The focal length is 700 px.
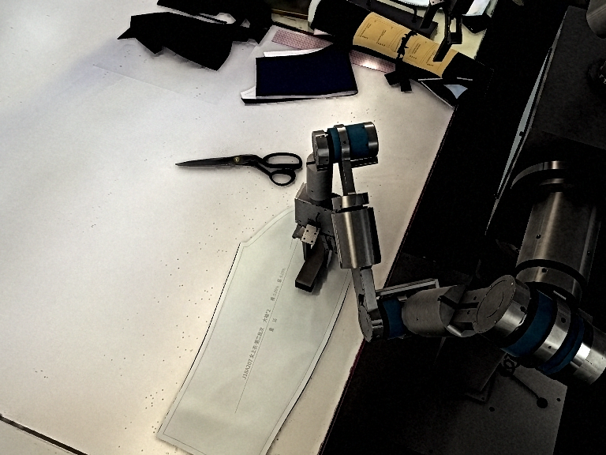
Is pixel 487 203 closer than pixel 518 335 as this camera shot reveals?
No

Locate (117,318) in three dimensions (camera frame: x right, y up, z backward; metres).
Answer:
(-0.376, -0.185, -1.414)

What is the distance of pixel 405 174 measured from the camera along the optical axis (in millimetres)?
1619

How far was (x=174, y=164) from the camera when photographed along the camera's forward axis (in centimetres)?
162.8

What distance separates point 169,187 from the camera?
1.592m

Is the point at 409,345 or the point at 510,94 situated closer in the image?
the point at 409,345

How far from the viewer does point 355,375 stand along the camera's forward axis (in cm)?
188.4

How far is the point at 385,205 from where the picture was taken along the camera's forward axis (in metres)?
1.570

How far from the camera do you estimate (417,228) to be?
2528 mm

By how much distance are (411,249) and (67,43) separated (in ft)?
4.338

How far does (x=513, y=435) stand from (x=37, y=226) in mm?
1281

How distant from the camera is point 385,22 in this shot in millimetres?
1800

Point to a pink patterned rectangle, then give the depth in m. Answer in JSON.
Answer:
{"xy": [303, 42], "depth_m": 1.849}

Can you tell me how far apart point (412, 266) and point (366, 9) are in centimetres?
74.7

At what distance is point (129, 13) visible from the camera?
1.906 metres

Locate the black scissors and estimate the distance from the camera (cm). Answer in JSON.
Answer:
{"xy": [248, 161], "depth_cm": 161.8}

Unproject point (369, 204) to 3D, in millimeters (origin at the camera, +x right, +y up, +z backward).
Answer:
(151, 51, -1571)

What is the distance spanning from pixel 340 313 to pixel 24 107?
947mm

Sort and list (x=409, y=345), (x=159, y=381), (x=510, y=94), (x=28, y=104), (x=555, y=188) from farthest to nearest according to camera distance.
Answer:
(x=510, y=94) → (x=409, y=345) → (x=28, y=104) → (x=159, y=381) → (x=555, y=188)
